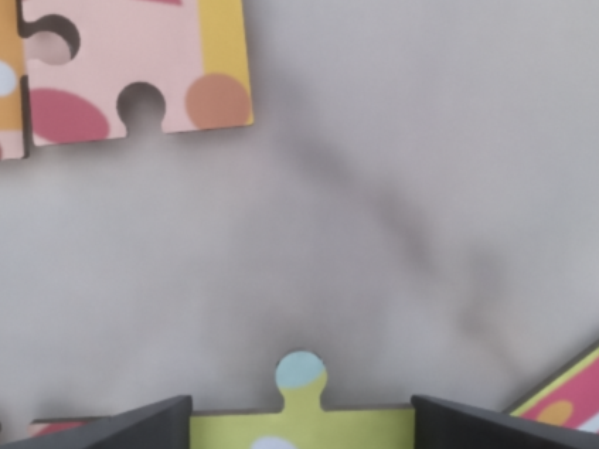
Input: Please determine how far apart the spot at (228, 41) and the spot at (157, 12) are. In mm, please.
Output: roughly 18 mm
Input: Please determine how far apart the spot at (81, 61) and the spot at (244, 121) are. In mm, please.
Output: roughly 40 mm
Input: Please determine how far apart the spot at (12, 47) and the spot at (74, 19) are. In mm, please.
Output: roughly 17 mm
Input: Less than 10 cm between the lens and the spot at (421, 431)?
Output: yes
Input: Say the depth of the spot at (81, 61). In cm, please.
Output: roughly 8.8 cm
